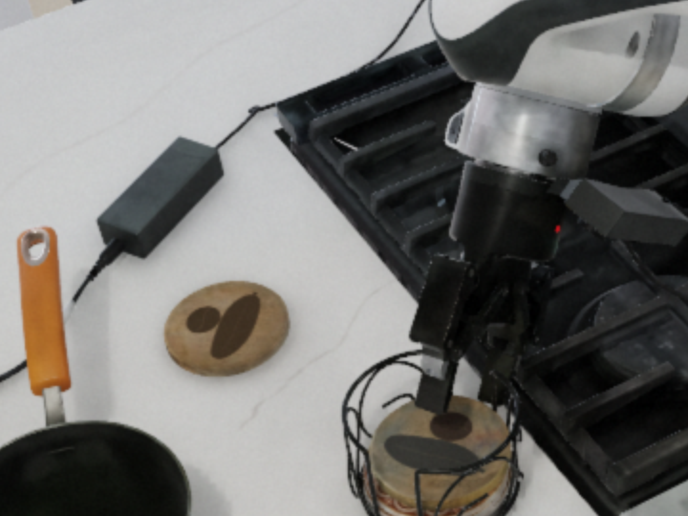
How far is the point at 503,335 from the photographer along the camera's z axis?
44.99 inches

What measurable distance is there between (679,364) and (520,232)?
8.04 inches

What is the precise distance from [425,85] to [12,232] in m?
0.390

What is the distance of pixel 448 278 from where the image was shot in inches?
41.10

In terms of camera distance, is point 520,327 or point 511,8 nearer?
point 511,8

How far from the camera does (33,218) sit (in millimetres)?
1436

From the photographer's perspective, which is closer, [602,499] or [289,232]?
[602,499]

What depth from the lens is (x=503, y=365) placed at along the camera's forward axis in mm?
1148

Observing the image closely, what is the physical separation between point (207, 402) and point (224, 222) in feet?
0.697

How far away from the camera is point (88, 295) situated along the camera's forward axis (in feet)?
4.424

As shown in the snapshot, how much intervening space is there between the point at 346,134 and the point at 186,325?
0.266 meters

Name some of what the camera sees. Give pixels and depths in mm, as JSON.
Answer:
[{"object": "brown coaster", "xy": [205, 322], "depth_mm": 1289}]

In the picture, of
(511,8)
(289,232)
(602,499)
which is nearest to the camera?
(511,8)

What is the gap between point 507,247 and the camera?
1066 millimetres

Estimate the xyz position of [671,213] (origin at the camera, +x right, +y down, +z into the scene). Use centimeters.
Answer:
(22.2, -3.0, 108.7)

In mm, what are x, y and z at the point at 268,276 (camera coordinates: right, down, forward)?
(-62, 15, 1335)

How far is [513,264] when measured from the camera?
3.614 ft

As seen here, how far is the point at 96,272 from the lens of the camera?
4.402 feet
